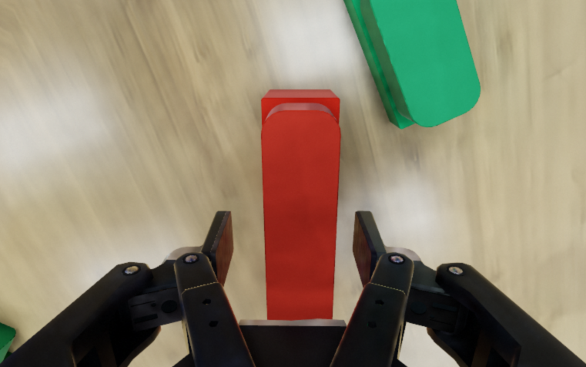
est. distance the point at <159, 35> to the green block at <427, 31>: 4.7 inches
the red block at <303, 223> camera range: 5.2 inches
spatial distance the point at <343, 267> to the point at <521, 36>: 5.9 inches
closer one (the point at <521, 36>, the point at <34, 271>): the point at <521, 36>
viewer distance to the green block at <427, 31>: 5.0 inches
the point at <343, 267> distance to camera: 8.2 inches
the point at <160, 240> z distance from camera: 8.0 inches
